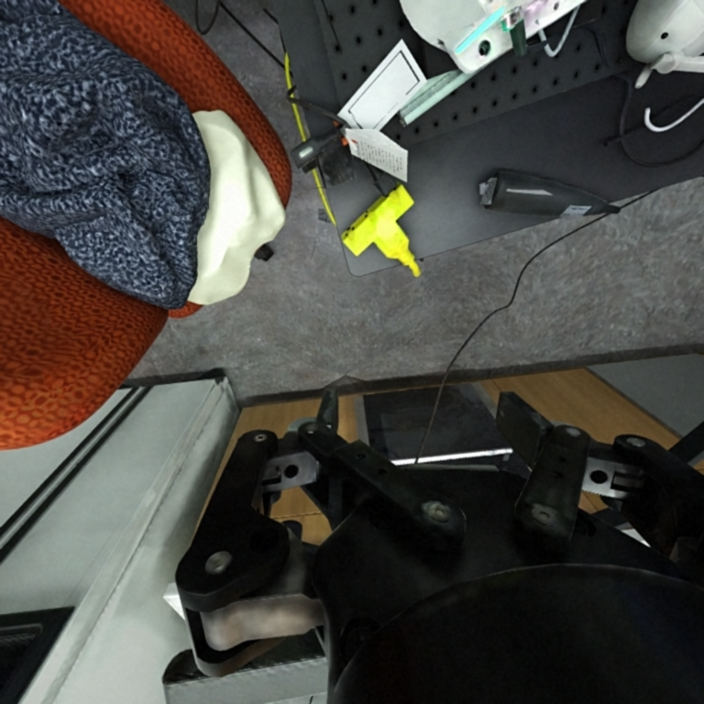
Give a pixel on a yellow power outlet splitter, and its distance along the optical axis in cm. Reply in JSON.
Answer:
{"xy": [387, 207], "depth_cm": 40.3}

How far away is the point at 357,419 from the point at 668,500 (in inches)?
46.52

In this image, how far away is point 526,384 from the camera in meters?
1.360

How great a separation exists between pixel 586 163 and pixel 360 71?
13.56 inches

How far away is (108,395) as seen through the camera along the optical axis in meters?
0.496

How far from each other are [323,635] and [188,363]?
156.4 cm

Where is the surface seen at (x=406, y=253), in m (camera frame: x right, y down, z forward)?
(0.084, -0.152, 0.453)

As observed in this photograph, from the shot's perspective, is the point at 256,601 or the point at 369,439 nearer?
the point at 256,601

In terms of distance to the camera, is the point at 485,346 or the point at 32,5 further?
the point at 485,346

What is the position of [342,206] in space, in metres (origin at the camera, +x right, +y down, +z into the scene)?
(-0.014, -0.216, 0.436)

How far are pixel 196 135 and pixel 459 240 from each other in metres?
0.482

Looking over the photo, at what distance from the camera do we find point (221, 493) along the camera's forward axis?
0.269 ft

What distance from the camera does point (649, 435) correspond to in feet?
3.457

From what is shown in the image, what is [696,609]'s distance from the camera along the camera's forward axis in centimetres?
3.4

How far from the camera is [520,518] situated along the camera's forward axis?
0.071 m

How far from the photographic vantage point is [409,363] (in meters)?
1.494

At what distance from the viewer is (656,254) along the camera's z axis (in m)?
1.284

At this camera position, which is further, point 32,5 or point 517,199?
point 32,5
